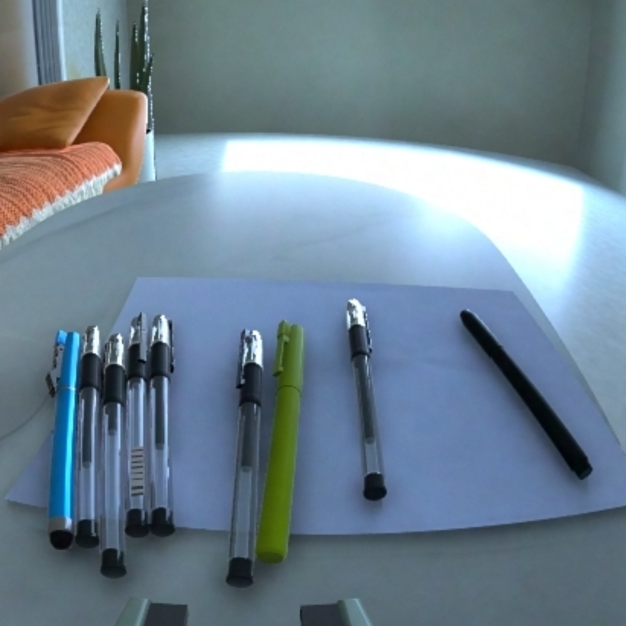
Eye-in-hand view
(1) distance from the clear pen at (157, 504) to the surface at (416, 236), in centimetres?
Solution: ~35.9 cm
(2) Which one is deeper in the image, the surface at (416, 236) or the clear pen at (157, 504)?
Solution: the surface at (416, 236)
(3) Which has more distance from the camera: the surface at (344, 558) or the surface at (415, 454)?
Solution: the surface at (415, 454)
(4) Depth of the surface at (552, 491) from the viewer, in centimetres?
Solution: ~17.9 cm
(5) What's the distance to the surface at (247, 396) from the camera position, in centimetres?
Solution: ~20.9 cm
(6) What's the camera's distance to the surface at (281, 221), in centimetres?
Solution: ~45.4 cm
(7) What depth would a depth sensor at the camera report for the surface at (329, 418), in centimetres?
Solution: ~21.6 cm
